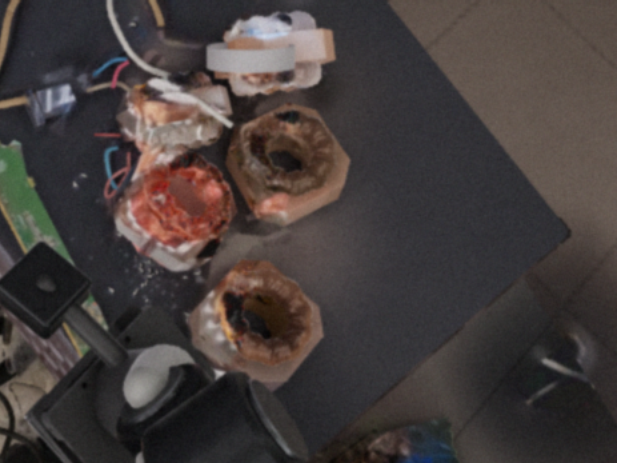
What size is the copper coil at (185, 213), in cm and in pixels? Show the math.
Real size: about 9.4 cm
Edge pixels: (126, 176), (222, 237)
Size in the image = sqrt((222 - 126)^2 + (237 - 176)^2) = 114 px
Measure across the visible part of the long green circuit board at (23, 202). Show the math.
Real size: about 3.4 cm
Edge pixels: (4, 213), (38, 195)
Size in the image = sqrt((38 - 4)^2 + (213 - 195)^2) = 38 px
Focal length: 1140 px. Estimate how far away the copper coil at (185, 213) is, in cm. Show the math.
Distance from the camera = focal length * real size / size in the image = 1140 * 9.4 / 114 = 94.0 cm
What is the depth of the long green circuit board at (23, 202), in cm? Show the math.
Distance from the camera = focal length * real size / size in the image = 1140 * 3.4 / 38 = 102.0 cm
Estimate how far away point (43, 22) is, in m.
1.009
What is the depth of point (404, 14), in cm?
166.3
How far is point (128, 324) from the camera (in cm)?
73.2
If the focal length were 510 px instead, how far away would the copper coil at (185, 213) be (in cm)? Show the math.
Distance from the camera = focal length * real size / size in the image = 510 * 9.4 / 114 = 42.1 cm
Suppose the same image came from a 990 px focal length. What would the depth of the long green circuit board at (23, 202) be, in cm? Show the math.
Distance from the camera = focal length * real size / size in the image = 990 * 3.4 / 38 = 88.6 cm
